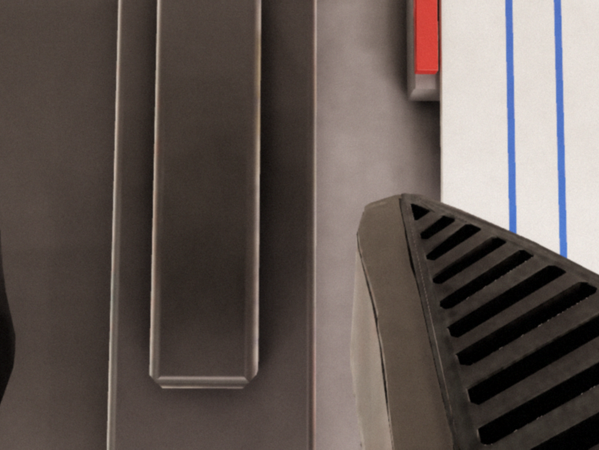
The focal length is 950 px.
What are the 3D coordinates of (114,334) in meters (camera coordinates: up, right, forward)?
(-0.019, -0.032, 0.165)

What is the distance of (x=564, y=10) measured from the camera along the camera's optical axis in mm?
196

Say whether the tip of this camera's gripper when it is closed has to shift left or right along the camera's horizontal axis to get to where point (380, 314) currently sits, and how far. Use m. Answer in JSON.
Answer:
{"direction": "right", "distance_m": 0.023}

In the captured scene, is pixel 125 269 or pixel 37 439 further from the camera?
pixel 37 439

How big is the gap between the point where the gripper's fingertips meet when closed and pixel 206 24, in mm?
42

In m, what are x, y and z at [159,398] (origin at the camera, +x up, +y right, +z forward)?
(-0.030, -0.024, 0.163)

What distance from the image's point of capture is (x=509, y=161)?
0.192m

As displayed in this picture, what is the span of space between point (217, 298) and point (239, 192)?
0.054 feet

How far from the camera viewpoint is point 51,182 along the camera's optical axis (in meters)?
0.215

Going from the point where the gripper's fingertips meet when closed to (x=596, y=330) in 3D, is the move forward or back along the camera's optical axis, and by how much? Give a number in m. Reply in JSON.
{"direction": "back", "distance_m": 0.026}

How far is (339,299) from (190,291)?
0.206 ft

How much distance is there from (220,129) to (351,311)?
6.7 centimetres

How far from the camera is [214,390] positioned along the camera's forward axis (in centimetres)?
16.3

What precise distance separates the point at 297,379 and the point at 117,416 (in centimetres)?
3.1

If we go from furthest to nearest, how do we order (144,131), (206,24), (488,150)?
(488,150), (144,131), (206,24)

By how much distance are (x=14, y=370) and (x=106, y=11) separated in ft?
0.276

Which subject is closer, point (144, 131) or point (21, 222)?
point (144, 131)

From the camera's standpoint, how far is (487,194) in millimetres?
191

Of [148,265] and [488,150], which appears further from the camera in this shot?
[488,150]

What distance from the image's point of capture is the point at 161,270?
143mm

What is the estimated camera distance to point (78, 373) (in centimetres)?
21.0

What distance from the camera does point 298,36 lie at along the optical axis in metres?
0.171

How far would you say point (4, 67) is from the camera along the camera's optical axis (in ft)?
0.714

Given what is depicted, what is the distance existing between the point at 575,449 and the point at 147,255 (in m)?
0.095

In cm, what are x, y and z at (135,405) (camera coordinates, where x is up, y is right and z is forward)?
(-3.1, -2.8, 16.3)

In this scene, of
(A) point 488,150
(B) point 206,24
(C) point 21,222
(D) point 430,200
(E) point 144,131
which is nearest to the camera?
(D) point 430,200

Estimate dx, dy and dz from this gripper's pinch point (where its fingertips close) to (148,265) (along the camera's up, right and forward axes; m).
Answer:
(-0.001, -0.011, 0.038)
